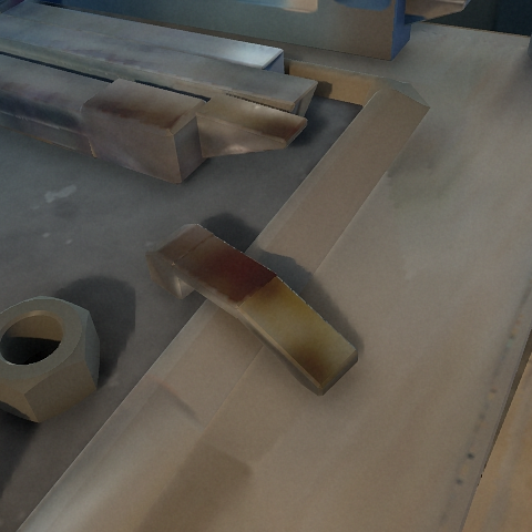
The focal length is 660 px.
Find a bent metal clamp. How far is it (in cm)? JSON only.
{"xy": [309, 353], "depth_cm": 12.8}
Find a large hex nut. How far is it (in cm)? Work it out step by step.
Position in the image: (80, 356)
Opposite edges: (11, 307), (67, 409)
Span in the image = √((67 − 11)² + (409 − 307)²) = 116 px
True span ≈ 2.4 cm
Distance = focal length × true span / span in the image = 660 × 2.4 / 116 = 13.7 cm
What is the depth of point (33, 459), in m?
0.125
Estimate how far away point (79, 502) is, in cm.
11.2
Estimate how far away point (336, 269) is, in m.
0.152
